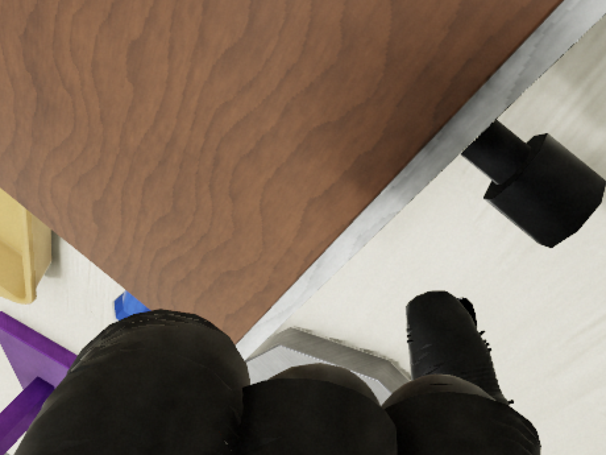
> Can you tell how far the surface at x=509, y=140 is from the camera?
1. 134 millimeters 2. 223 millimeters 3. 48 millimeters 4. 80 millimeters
1.
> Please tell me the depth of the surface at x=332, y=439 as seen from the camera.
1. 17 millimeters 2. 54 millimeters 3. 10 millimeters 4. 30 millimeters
2.
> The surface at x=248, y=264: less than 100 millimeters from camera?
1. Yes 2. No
2.
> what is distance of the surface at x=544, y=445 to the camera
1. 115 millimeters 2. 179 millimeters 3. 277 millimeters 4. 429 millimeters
3.
